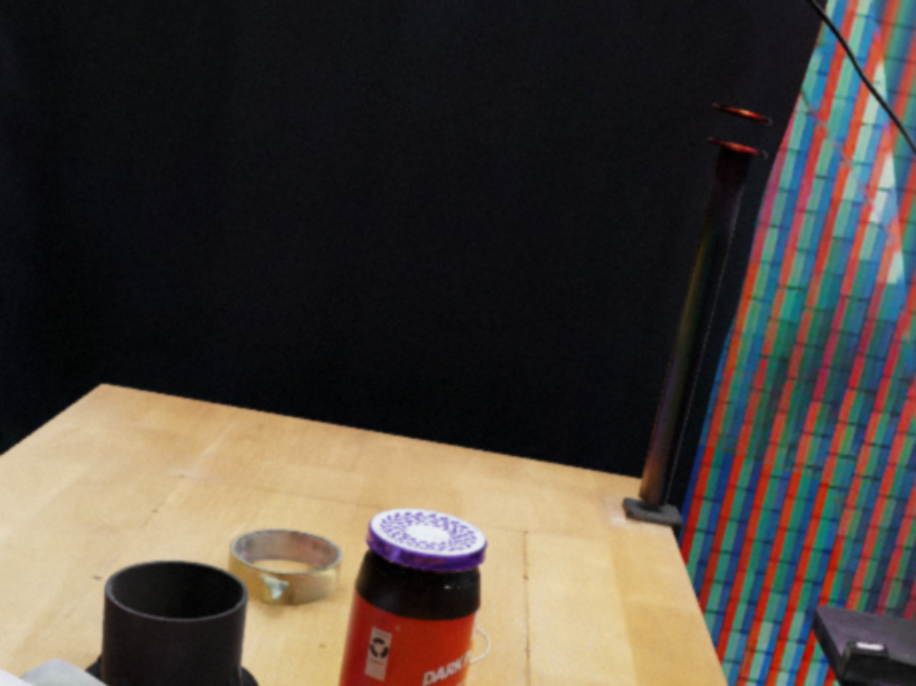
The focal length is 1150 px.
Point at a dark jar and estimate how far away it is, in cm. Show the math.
Position in the image: (388, 619)
Edges: (344, 651), (467, 673)
Size in the image = sqrt((467 - 344)^2 + (673 - 651)^2) = 125 px
Physical size: about 6.9 cm
Depth = focal length * physical size / size in the image = 1150 * 6.9 / 125 = 63.5 cm
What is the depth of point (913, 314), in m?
1.430
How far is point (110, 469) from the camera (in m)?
0.989
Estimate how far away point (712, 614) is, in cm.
156.5
